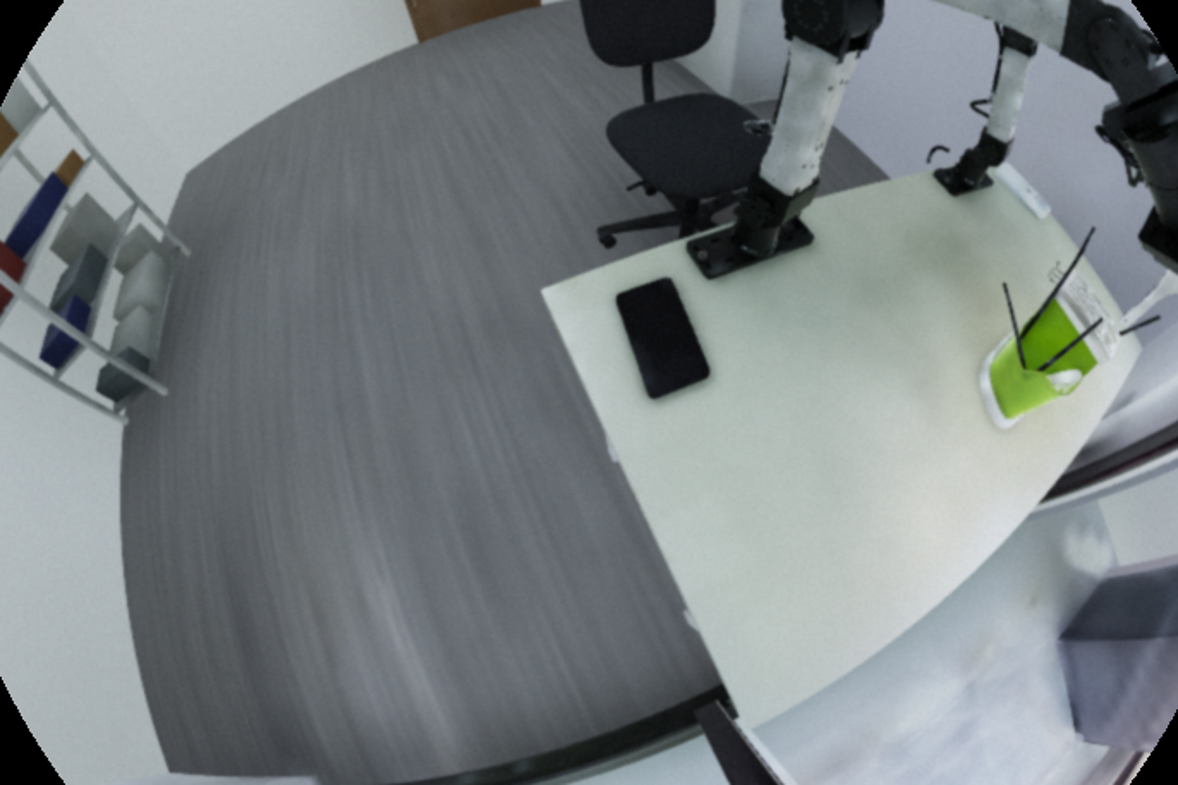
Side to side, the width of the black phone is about 8 centimeters.
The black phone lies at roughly 55 centimeters from the camera.
